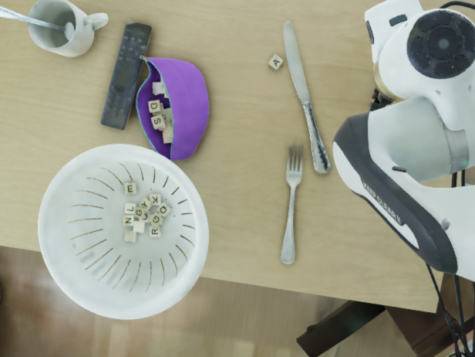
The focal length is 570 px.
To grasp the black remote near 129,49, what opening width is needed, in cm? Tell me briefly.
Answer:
About 4.5 cm.
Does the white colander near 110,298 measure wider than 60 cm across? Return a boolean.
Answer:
False
